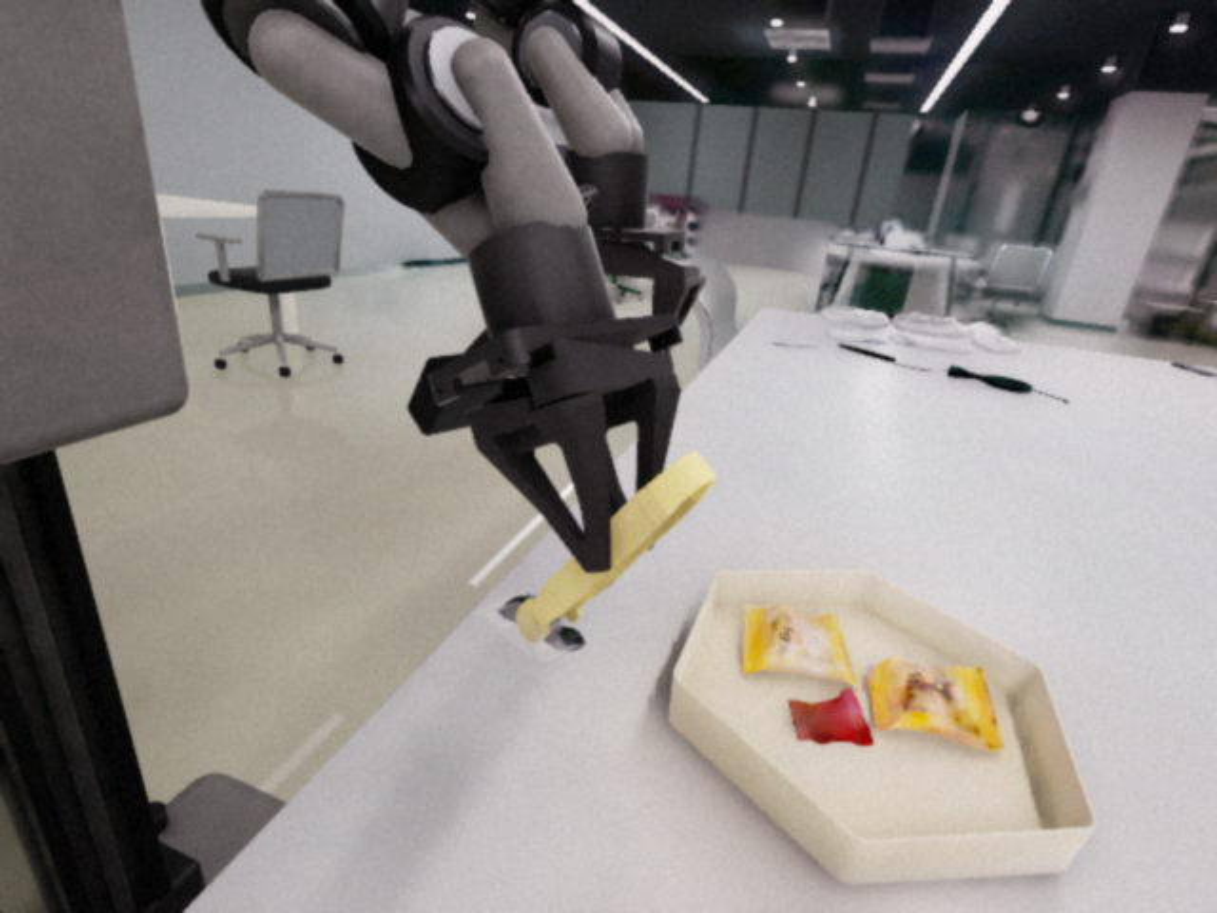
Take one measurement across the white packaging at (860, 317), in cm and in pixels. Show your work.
Actual size ≈ 17.5 cm
Edge pixels: (819, 311), (889, 322)
Size in pixels = √((889 - 819)² + (322 - 311)²) = 71 px
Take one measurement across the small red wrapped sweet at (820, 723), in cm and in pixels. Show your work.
Actual size ≈ 3.9 cm
Edge pixels: (795, 729), (863, 715)
Size in pixels = √((863 - 795)² + (729 - 715)²) = 69 px
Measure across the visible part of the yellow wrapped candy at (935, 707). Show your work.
Actual size ≈ 4.0 cm
Edge pixels: (932, 734), (940, 667)
Size in pixels = √((940 - 932)² + (734 - 667)²) = 67 px
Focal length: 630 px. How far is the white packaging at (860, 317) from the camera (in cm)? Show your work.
Depth = focal length × actual size / size in pixels = 630 × 17.5 / 71 = 155.3 cm
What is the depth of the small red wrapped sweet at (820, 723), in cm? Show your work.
Depth = focal length × actual size / size in pixels = 630 × 3.9 / 69 = 35.6 cm
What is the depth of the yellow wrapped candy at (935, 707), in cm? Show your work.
Depth = focal length × actual size / size in pixels = 630 × 4.0 / 67 = 37.6 cm
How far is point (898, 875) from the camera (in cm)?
27.6
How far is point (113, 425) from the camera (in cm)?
42.5
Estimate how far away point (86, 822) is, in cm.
60.3
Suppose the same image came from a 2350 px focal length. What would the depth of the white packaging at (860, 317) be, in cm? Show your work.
Depth = focal length × actual size / size in pixels = 2350 × 17.5 / 71 = 579.2 cm
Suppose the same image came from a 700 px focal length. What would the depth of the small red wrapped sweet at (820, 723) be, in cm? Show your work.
Depth = focal length × actual size / size in pixels = 700 × 3.9 / 69 = 39.6 cm
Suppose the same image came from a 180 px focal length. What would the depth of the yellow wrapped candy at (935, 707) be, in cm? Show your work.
Depth = focal length × actual size / size in pixels = 180 × 4.0 / 67 = 10.7 cm
